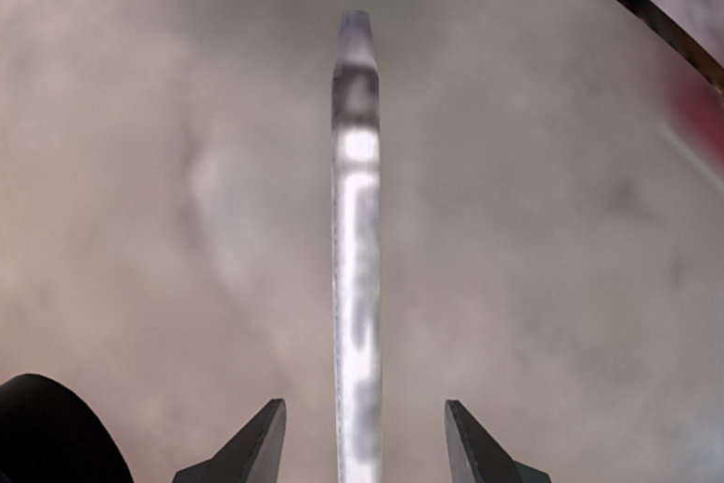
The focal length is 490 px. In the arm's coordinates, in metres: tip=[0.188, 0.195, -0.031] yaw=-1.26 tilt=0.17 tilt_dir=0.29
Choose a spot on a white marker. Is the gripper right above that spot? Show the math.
White marker: pixel (355, 50)
Going straight down, the gripper lands at: (365, 396)
Error right in the image ≈ -0.001 m
Error up in the image ≈ 0.077 m
Image right, in the arm's axes = (cos(yaw), sin(yaw)) = (cos(-1.26), sin(-1.26)) = (0.306, -0.952)
Image up, in the arm's axes = (-sin(yaw), cos(yaw)) = (0.952, 0.306)
Move = error right × image right + error up × image up = -0.001 × (0.306, -0.952) + 0.077 × (0.952, 0.306) = (0.073, 0.025) m
Target = tip + move = (0.188, 0.195) + (0.073, 0.025) = (0.261, 0.220) m
Distance to move = √(0.073² + 0.025²) = 0.077 m
Lined up (within 0.02 m)? 0.077 ≥ 0.02, so no
